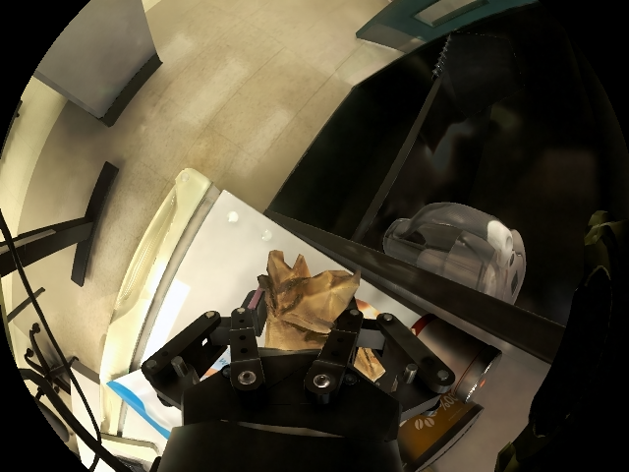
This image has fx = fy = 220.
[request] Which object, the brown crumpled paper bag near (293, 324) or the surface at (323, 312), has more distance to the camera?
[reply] The brown crumpled paper bag near (293, 324)
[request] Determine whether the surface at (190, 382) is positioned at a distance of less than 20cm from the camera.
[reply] Yes
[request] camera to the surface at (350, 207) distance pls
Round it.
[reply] 104cm
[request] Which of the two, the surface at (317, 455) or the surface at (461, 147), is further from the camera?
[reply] The surface at (461, 147)
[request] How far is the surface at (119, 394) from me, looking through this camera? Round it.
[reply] 15cm
